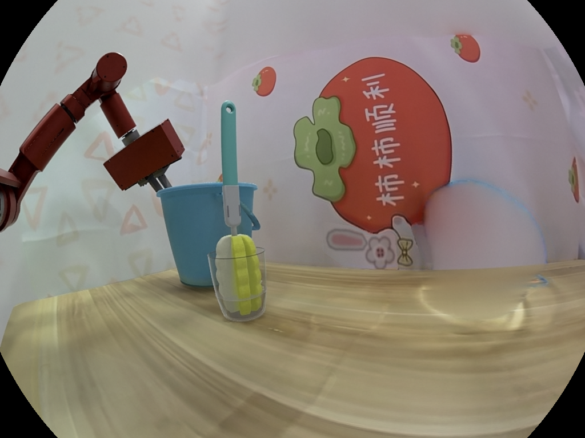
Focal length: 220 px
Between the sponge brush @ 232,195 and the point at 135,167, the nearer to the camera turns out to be the sponge brush @ 232,195.
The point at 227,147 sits 25.8 cm from the camera.
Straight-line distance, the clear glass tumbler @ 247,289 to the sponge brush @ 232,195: 11.4 cm.
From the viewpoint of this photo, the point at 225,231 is 35.5 cm away.
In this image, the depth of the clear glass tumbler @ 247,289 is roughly 24.2 cm.
